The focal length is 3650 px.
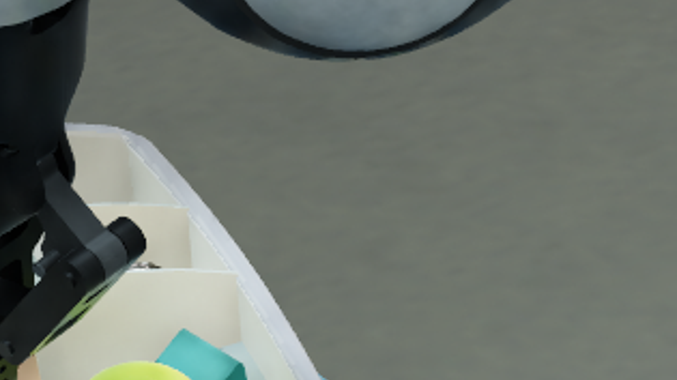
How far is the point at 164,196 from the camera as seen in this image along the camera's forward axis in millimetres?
1199

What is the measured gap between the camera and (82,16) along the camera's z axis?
0.962 m

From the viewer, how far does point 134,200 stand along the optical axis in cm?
123.4

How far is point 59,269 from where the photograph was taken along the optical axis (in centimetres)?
97.9

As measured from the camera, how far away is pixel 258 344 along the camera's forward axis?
1.115 meters

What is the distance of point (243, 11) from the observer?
0.814 meters

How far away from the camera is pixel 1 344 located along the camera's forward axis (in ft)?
3.331

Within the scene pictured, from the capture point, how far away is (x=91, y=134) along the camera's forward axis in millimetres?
1222

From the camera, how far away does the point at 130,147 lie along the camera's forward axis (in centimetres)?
122.6
